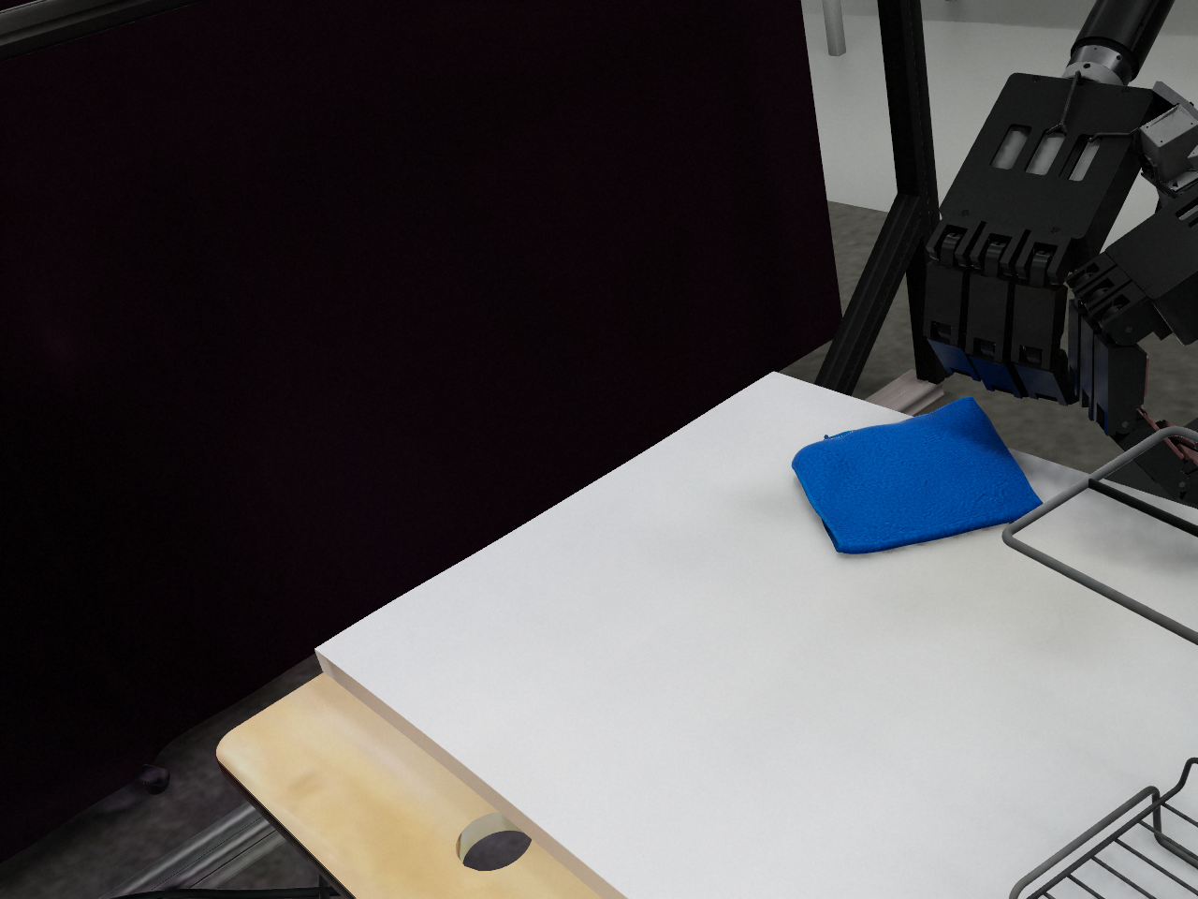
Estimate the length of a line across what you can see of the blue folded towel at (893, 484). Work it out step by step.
True span ≈ 15.6 cm
Opposite edges: (812, 506), (1010, 453)
Span in pixels = √((1010 - 812)² + (506 - 453)²) = 205 px
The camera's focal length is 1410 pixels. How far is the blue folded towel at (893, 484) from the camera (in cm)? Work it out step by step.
Distance from the camera = focal length × true span / span in pixels = 1410 × 15.6 / 205 = 107.3 cm
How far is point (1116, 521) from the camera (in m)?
1.000
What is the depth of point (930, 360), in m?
2.364
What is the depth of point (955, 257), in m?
0.982
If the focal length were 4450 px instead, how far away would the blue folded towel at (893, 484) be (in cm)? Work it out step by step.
Distance from the camera = focal length × true span / span in pixels = 4450 × 15.6 / 205 = 338.6 cm
